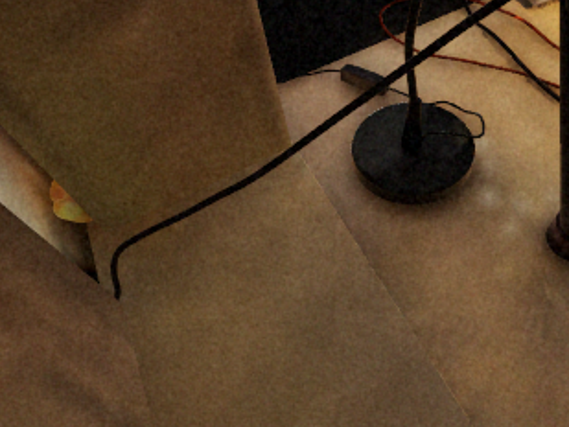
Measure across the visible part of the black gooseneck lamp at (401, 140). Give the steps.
Real span ≈ 12.0 cm
Endpoints: (373, 112), (454, 193)
Span in the image = √((454 - 373)² + (193 - 112)²) = 115 px
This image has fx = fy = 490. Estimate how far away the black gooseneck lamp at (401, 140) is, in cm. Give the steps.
Distance = focal length × real span / span in the image = 490 × 12.0 / 115 = 51.1 cm
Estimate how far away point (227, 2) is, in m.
0.38
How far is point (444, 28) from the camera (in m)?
0.61
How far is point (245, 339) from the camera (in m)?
0.44
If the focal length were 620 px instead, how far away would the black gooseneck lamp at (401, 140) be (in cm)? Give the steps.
Distance = focal length × real span / span in the image = 620 × 12.0 / 115 = 64.7 cm
